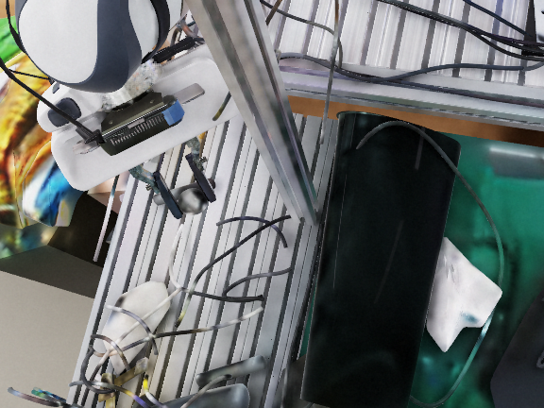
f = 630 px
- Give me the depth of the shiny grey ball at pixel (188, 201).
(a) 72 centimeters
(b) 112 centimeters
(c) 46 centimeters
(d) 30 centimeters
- a
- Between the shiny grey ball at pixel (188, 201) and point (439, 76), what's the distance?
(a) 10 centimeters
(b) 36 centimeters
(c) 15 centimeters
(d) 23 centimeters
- b
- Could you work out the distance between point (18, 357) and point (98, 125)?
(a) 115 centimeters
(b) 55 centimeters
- a
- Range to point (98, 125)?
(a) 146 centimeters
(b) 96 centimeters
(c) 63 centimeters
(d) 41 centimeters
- c
